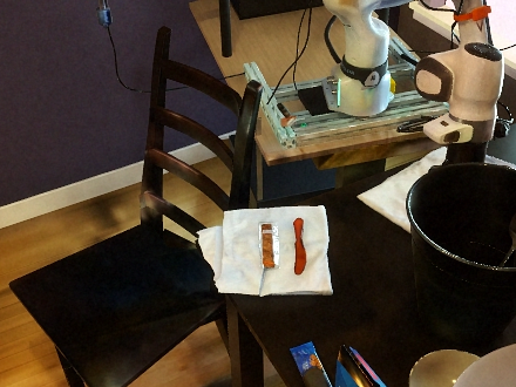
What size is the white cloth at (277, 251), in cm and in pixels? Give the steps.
Real span ≈ 27.4 cm
Edge pixels: (202, 254), (326, 250)
Span in pixels = √((326 - 202)² + (254 - 250)²) = 124 px
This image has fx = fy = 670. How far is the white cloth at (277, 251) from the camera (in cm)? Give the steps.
Depth = focal length · real span / span in pixels = 670 · 27.4 / 124 = 148.0 cm
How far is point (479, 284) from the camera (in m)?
1.115
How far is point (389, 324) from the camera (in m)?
1.338
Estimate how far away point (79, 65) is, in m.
2.523
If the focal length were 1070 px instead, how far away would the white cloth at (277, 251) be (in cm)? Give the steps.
Depth = focal length · real span / span in pixels = 1070 · 27.4 / 124 = 236.4 cm
